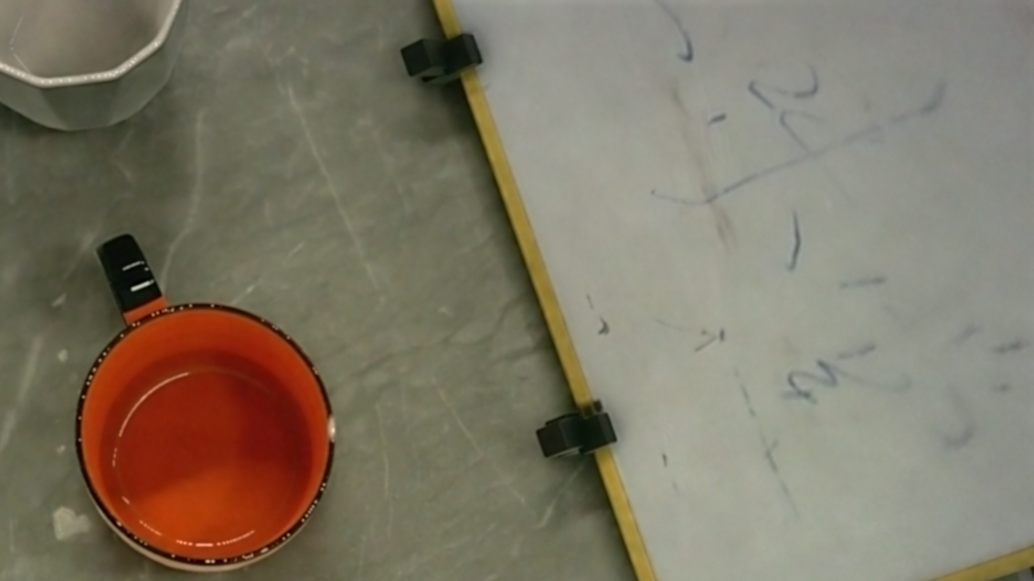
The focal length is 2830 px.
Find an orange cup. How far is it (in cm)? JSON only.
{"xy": [195, 445], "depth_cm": 103.7}
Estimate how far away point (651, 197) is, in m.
1.009
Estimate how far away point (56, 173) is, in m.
1.046
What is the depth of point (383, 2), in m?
1.060
